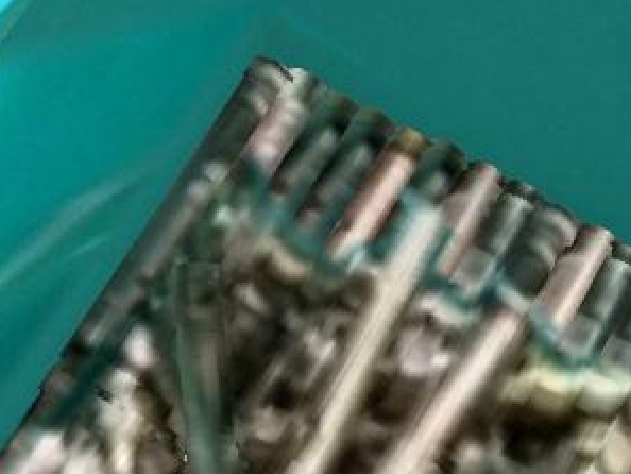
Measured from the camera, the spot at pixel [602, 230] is 8.8 in away.
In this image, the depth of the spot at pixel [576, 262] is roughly 8.7 in.
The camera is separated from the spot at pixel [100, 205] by 7.8 in.
